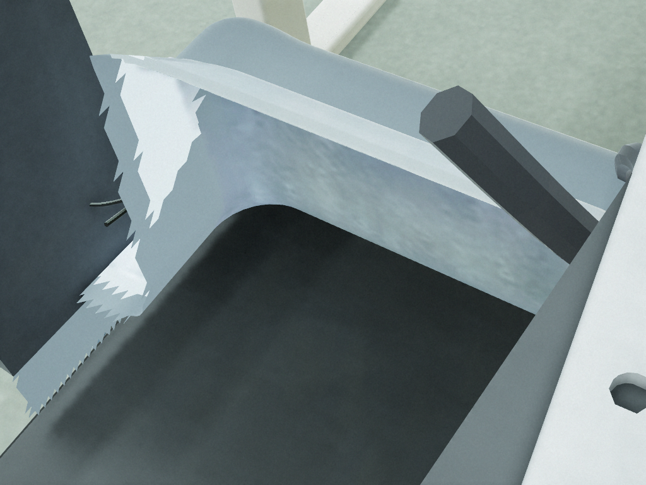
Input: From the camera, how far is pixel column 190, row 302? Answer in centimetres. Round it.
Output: 86 centimetres.
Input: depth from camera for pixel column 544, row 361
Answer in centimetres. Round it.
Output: 14 centimetres.
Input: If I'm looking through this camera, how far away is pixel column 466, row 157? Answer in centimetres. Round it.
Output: 22 centimetres.
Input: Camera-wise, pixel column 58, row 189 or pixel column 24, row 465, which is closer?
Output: Pixel column 58, row 189.
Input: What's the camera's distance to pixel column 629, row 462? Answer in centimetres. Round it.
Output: 12 centimetres.
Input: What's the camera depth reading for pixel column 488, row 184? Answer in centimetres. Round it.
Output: 23 centimetres.
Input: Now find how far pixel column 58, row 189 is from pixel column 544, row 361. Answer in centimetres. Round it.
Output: 46 centimetres.
